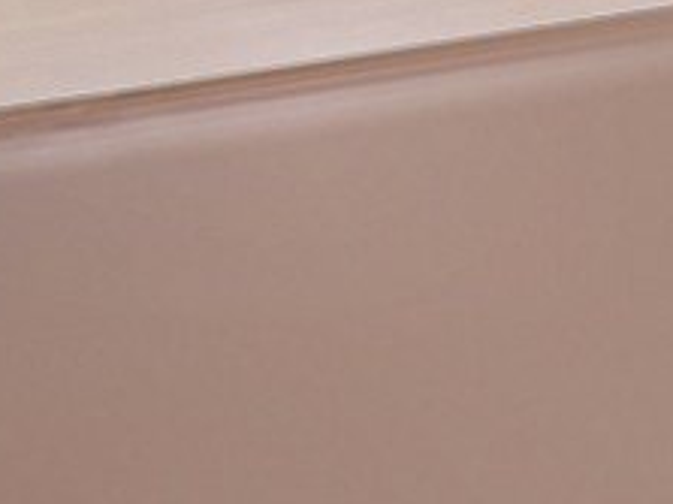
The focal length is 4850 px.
**Please report the distance between the lens and the point at 267,451. Use centimeters. No need to be exact. Leave out the unit.**
175

**At what distance from the camera does the point at 360,143 appear (centimeters)? No need to be exact. Leave out the unit.**
188

**Checking: how far is the point at 363,182 from my camera right now (centimeters)? No need to be exact. Leave out the unit.**
186

**How far is the point at 632,354 from the point at 95,218 (centimeters)? No need to be exact. Leave out the unit.**
22

